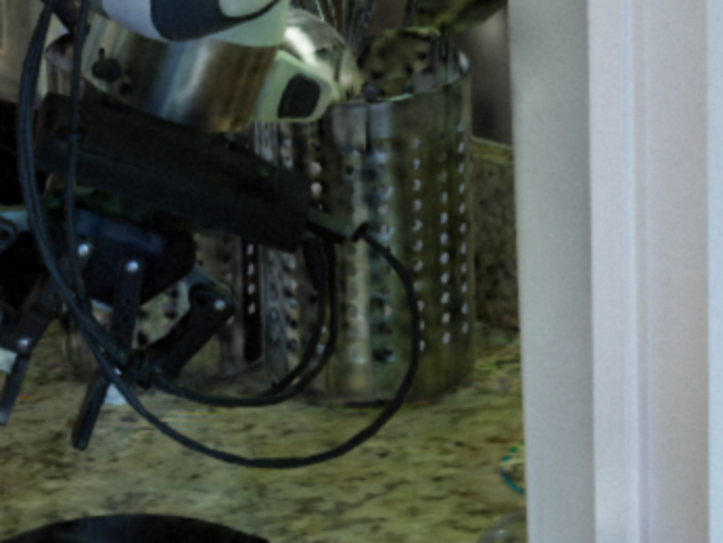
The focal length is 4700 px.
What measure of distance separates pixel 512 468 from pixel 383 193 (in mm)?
233

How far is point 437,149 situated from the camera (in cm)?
255.0

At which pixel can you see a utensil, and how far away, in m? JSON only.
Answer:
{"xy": [377, 55], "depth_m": 2.514}

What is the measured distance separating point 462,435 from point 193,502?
0.546 ft

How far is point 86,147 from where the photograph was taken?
7.064ft

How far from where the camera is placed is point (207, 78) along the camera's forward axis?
7.230 feet

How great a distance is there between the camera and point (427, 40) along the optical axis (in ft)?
8.168

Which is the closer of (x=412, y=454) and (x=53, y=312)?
(x=53, y=312)

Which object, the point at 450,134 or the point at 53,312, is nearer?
the point at 53,312

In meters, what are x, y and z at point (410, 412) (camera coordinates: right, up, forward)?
(0.027, -0.077, 2.582)

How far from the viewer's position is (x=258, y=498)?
8.111 feet

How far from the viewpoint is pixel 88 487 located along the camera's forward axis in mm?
2493

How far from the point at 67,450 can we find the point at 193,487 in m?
0.091

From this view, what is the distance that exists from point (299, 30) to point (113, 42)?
0.248 metres

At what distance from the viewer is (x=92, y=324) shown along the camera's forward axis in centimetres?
212.9

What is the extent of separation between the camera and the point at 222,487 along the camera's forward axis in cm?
248.7

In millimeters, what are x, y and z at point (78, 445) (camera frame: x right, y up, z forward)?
(-138, -85, 2294)
